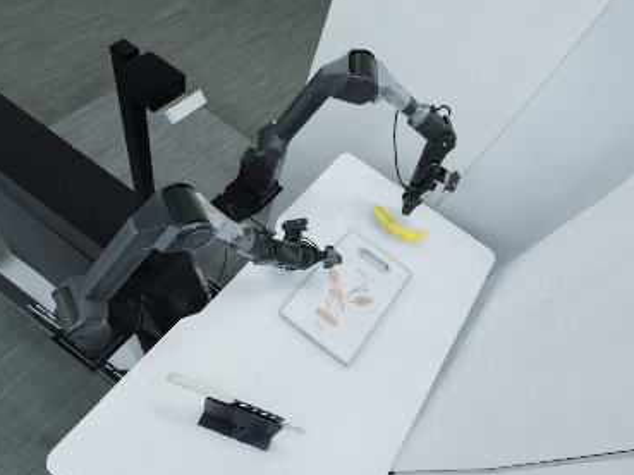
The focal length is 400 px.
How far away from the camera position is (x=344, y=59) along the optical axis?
2.991ft

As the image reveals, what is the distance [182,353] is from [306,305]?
32.6 centimetres

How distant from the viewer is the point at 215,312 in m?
0.941

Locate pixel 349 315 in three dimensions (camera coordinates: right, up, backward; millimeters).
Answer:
(85, -201, -1027)

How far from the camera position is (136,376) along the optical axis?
803mm

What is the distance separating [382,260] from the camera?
116.3cm

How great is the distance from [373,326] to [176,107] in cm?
67.5

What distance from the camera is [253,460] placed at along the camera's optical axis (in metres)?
0.766

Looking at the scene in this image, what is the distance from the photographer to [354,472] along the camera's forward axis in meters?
0.808

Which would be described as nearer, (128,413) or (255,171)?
(128,413)

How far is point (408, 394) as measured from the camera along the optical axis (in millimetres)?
953

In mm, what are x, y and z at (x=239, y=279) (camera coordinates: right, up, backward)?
(-196, -106, -1012)

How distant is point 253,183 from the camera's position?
1.135 m

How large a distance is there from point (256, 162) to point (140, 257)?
0.479m

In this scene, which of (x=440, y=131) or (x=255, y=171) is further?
(x=255, y=171)

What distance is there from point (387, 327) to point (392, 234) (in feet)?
1.029

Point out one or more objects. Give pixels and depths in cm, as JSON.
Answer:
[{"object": "black stand", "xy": [255, 436], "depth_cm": 79.1}, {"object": "white cutting board", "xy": [351, 291], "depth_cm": 107.2}]

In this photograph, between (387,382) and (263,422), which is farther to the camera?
(387,382)
